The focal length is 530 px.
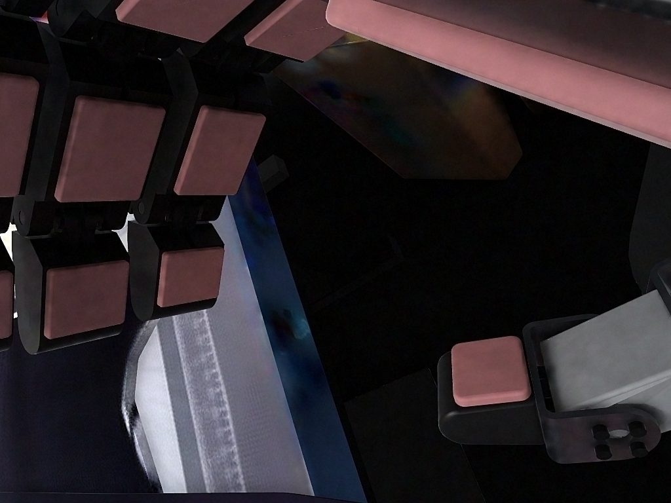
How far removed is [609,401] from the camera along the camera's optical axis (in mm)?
132

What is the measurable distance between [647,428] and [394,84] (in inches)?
25.41

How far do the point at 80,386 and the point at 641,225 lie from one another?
46.7 centimetres

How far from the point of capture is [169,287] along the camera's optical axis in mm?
173

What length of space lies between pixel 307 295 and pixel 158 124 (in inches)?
36.59

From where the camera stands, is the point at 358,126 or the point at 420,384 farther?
the point at 420,384

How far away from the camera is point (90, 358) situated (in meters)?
0.318

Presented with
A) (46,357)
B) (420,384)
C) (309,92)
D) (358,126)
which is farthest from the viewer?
(420,384)

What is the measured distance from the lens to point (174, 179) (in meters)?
0.161

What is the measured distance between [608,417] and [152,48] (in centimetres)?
14.8

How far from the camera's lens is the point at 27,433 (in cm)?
33.7

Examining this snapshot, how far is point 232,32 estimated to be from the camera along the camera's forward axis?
5.36 inches

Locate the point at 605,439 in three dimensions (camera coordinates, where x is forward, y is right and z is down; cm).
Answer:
(13.2, 6.7, 4.7)

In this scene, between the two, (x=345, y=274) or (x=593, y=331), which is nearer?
(x=593, y=331)

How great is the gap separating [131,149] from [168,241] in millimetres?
39

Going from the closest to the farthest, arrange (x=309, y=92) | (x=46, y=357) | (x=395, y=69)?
(x=46, y=357) < (x=395, y=69) < (x=309, y=92)

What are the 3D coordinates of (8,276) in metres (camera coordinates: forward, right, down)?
(0.132, -0.081, 0.006)

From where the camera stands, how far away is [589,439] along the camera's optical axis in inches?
5.34

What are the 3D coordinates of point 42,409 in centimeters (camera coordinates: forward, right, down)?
(33.3, -18.4, 9.9)

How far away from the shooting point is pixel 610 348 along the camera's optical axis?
0.461 ft

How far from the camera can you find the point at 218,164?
16.5cm

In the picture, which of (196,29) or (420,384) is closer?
(196,29)

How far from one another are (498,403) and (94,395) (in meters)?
0.251
